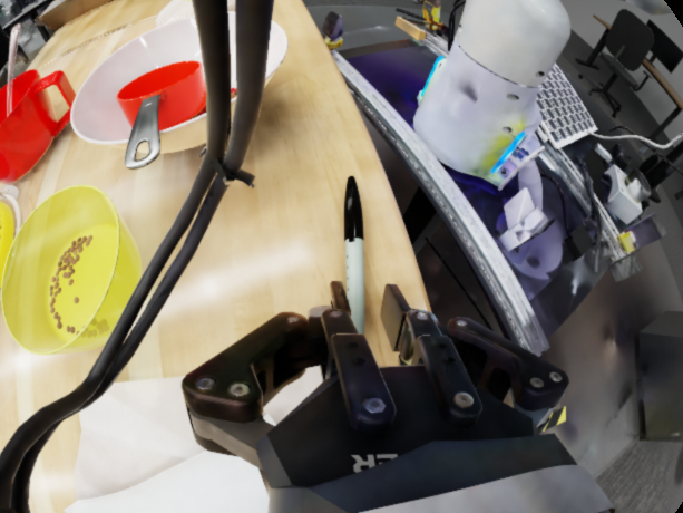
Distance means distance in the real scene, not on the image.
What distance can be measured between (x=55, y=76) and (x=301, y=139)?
0.28m

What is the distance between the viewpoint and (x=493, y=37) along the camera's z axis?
210 mm

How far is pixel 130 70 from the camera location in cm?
19.6

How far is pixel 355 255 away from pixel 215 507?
0.18 metres

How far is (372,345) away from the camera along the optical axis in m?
0.18

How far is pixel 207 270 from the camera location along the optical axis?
18.8 centimetres

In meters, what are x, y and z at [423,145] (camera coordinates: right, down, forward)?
(0.107, -0.141, 0.365)

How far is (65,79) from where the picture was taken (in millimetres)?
187

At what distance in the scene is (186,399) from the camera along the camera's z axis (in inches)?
2.84

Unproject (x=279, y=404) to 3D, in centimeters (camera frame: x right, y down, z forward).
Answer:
(-3.5, 8.6, 16.1)

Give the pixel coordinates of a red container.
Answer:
[27,139]

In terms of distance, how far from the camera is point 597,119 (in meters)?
0.53

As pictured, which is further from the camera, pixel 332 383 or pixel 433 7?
pixel 433 7

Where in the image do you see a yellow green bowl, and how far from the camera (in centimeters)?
(74, 218), 17.1 centimeters

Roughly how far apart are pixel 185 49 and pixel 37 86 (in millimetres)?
171

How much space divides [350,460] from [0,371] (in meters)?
0.31

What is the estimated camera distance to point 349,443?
0.214ft

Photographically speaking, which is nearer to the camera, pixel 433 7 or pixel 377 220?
pixel 377 220

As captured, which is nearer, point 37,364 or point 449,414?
point 449,414
